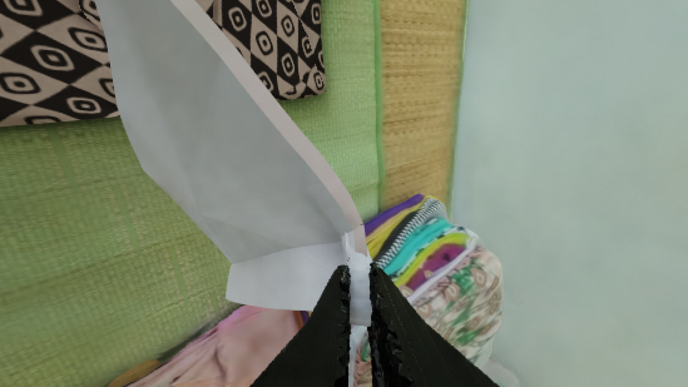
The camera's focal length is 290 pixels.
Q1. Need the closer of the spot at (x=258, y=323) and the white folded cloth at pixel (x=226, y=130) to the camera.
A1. The white folded cloth at pixel (x=226, y=130).

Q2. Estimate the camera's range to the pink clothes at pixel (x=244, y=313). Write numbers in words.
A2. Sixteen inches.

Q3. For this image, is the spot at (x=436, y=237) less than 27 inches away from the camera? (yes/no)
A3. Yes.

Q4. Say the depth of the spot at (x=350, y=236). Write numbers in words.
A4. Four inches.

